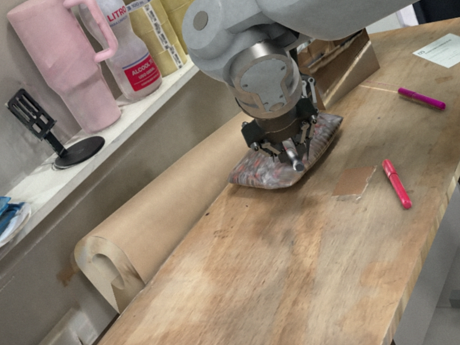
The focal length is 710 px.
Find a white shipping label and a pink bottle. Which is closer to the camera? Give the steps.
White shipping label: at (440, 52), depth ≈ 149.4 cm
Pink bottle: at (83, 82), depth ≈ 117.2 cm
Comparison: 117.2 < 149.4
Closer: pink bottle
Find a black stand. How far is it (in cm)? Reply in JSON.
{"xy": [90, 147], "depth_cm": 115.3}
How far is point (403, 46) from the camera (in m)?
1.604
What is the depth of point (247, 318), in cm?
95.9
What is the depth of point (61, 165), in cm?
113.2
